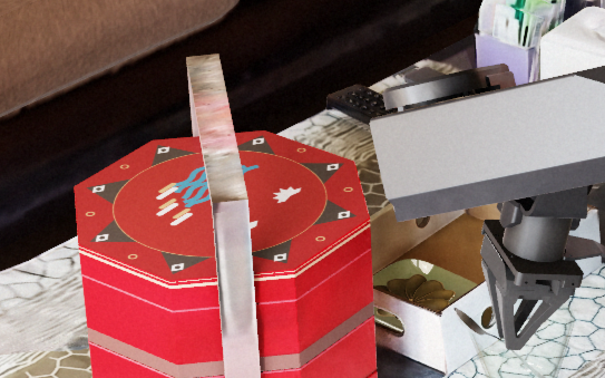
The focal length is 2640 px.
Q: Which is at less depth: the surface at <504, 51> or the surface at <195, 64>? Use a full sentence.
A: Measured from the camera, the closer of the surface at <504, 51> and the surface at <195, 64> is the surface at <195, 64>.
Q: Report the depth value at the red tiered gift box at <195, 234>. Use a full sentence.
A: The distance from the camera to the red tiered gift box at <195, 234> comes out to 232 centimetres.
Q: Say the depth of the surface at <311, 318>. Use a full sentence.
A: Along the camera's viewing axis, the surface at <311, 318> is 230 centimetres out.
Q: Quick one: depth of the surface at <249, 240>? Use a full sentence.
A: The surface at <249, 240> sits 223 centimetres from the camera.
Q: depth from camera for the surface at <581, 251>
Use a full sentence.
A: Seen from the camera, the surface at <581, 251> lies at a depth of 239 centimetres.
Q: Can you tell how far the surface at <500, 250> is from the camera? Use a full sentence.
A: Measured from the camera, the surface at <500, 250> is 238 centimetres away.
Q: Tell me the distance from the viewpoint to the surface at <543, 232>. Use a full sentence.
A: The range from the camera to the surface at <543, 232> is 235 centimetres.
